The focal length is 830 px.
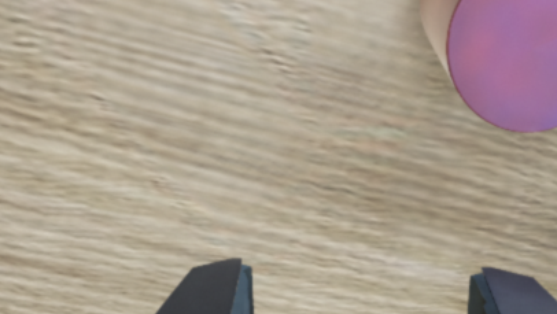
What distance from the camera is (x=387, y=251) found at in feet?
0.802

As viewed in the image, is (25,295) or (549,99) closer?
(549,99)

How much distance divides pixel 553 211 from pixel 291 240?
0.078 metres

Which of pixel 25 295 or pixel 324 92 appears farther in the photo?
pixel 25 295

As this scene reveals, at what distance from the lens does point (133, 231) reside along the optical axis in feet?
0.792

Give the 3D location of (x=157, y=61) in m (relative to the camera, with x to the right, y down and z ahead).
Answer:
(-0.032, -0.025, 0.219)

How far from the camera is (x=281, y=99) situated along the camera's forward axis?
0.734 feet

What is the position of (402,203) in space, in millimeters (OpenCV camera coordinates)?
(36, 14, 237)

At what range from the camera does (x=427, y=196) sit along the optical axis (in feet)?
0.776

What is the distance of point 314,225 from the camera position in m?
0.241

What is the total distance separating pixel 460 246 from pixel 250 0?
96mm

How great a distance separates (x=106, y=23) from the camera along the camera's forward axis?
0.215 meters

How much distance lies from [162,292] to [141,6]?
88 millimetres

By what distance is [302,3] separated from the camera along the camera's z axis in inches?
8.36

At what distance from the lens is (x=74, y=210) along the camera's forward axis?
23.9 centimetres

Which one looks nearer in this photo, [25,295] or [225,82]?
[225,82]
